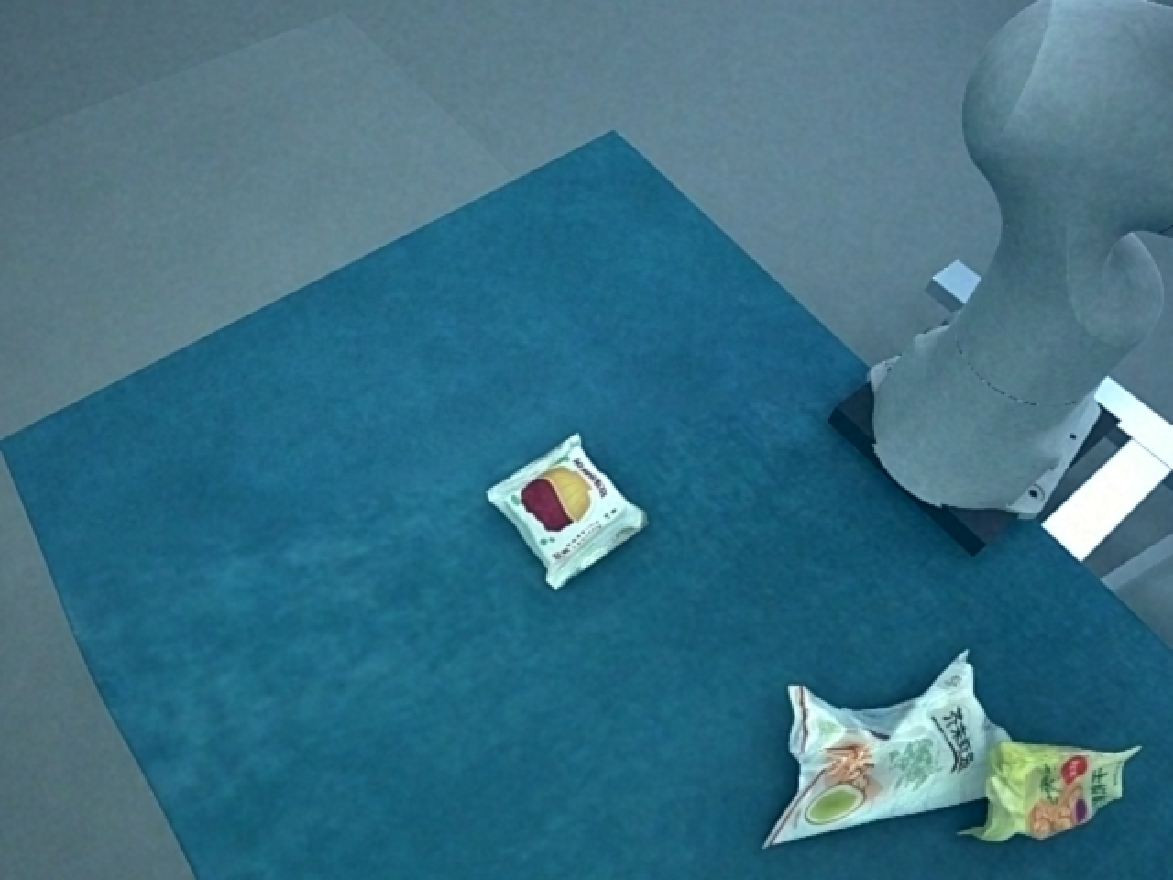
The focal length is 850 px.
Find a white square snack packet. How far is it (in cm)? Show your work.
Location: (558, 508)
Opposite edges: (533, 460), (602, 556)
Size in the image = sqrt((602 - 533)^2 + (556 - 460)^2) = 118 px
True size: about 10.3 cm
Distance from the camera = focal length * true size / size in the image = 850 * 10.3 / 118 = 74.2 cm
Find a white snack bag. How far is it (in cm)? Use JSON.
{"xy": [842, 748], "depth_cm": 58.4}
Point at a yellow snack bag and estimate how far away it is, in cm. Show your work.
Location: (1021, 778)
Opposite edges: (1047, 837), (1051, 746)
Size in the image = sqrt((1051 - 1047)^2 + (837 - 746)^2) = 91 px
True size: about 6.2 cm
Distance from the camera = focal length * true size / size in the image = 850 * 6.2 / 91 = 57.9 cm
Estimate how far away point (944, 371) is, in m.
0.66
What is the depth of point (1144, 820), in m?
0.63
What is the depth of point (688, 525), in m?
0.73
